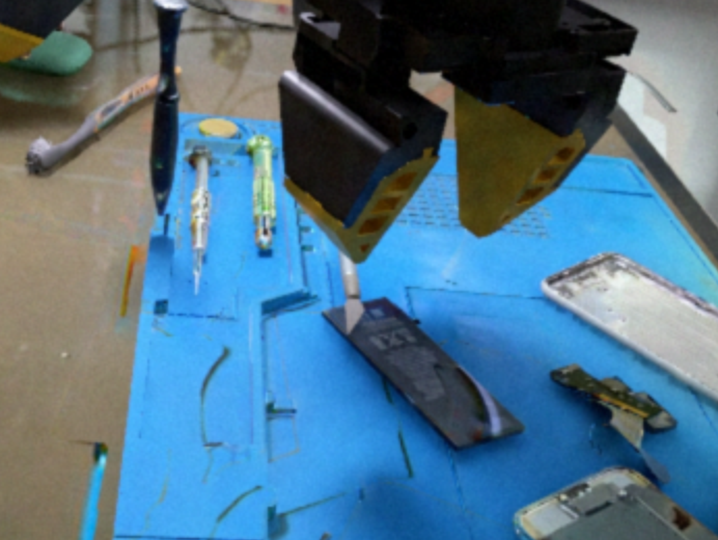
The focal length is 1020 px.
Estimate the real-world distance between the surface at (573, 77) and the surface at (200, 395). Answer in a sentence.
It comes to 7.3 in.

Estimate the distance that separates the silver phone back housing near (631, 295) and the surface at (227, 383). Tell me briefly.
8.7 in

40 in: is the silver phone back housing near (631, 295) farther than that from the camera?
No.

